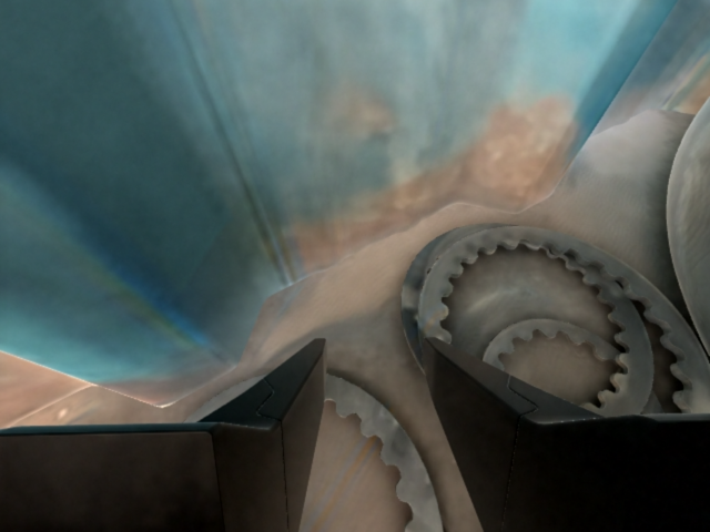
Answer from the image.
the small toothed steel ring @ 500,338 camera distance	14.6cm
foreground pick, the spot at 608,517 vs the spot at 143,371	the spot at 608,517
depth to the toothed metal ring @ 423,518	10.9cm
the spot at 479,470 observed depth	7.0cm
the toothed metal ring @ 423,518 distance from the spot at 315,114	14.7cm
